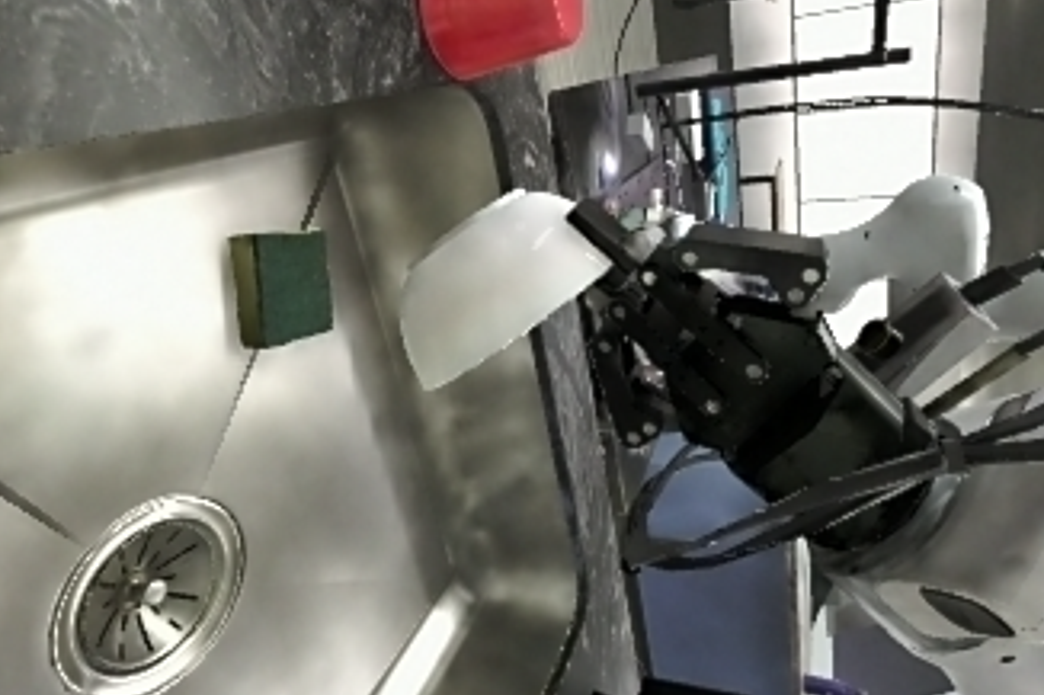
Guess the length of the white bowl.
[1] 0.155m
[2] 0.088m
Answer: 2
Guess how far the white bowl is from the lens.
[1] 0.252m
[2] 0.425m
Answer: 1
